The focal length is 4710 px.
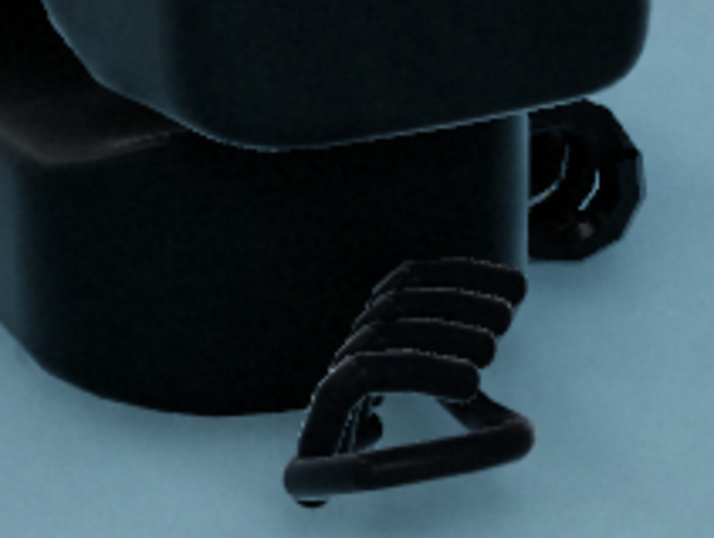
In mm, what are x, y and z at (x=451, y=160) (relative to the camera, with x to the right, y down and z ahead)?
(9, -10, 439)

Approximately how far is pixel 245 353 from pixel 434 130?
27mm

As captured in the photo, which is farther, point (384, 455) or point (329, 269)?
point (329, 269)

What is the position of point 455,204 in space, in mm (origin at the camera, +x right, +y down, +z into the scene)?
(9, -6, 441)

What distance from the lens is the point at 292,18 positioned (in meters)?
0.413

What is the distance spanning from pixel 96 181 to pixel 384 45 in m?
0.032

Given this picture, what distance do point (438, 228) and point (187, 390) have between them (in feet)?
0.092

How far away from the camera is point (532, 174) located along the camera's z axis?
19.06 inches

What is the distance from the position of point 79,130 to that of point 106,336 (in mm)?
20

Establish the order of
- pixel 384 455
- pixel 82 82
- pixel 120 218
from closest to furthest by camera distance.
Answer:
pixel 384 455 < pixel 120 218 < pixel 82 82

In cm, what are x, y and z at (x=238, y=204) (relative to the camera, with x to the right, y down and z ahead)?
(-1.1, -0.6, 43.1)

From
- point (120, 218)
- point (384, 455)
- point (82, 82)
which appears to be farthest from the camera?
point (82, 82)

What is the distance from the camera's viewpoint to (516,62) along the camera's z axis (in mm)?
424

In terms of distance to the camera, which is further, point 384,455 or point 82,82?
point 82,82

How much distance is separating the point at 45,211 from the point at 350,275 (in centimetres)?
2.9

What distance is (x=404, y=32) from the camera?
0.418m

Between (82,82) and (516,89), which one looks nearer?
(516,89)

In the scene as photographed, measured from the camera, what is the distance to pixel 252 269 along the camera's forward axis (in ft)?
1.424

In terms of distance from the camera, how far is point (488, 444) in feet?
1.324

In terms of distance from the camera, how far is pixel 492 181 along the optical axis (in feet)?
1.454

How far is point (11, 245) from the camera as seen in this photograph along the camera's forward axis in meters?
0.445

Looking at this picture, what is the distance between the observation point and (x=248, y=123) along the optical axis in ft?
1.363
